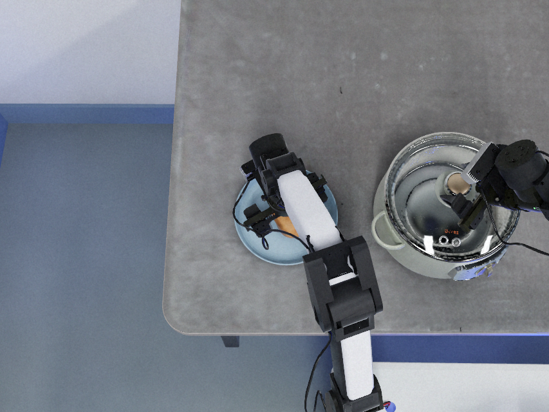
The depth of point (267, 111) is 1.49 m.
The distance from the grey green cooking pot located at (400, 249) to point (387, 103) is 0.34 m.
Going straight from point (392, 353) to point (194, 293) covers 0.90 m.
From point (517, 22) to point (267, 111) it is 0.56 m.
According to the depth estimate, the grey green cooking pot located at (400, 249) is 1.31 m from the camera.
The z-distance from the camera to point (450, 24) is 1.56 m.
